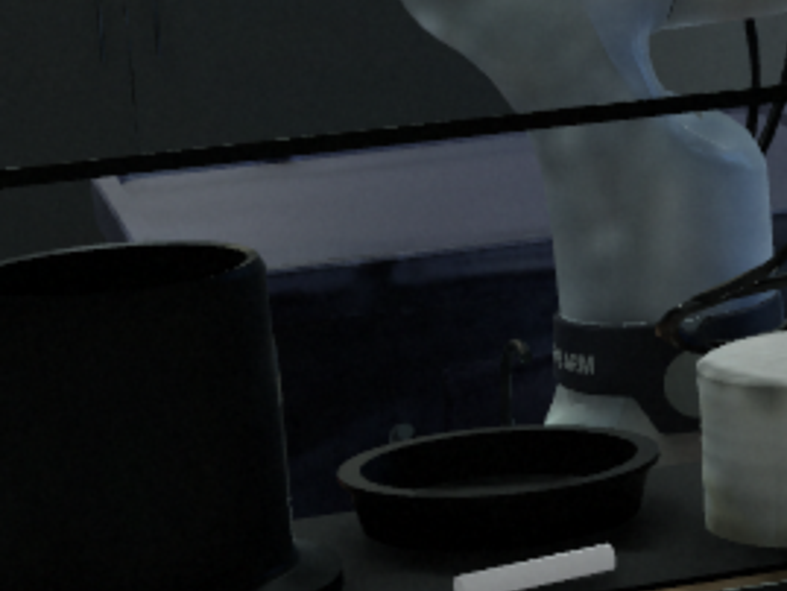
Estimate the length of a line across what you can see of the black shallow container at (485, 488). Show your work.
True span: about 6.7 cm
Opposite edges: (351, 499), (646, 477)
Span in pixels = sqrt((646 - 351)^2 + (499 - 477)^2) = 296 px
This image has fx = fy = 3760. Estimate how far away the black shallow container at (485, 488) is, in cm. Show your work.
Depth = focal length * true span / span in pixels = 3760 * 6.7 / 296 = 85.1 cm
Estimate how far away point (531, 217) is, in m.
2.162
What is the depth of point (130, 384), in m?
0.777
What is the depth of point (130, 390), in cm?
77.7
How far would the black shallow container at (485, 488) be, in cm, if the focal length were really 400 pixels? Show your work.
Depth = focal length * true span / span in pixels = 400 * 6.7 / 296 = 9.1 cm
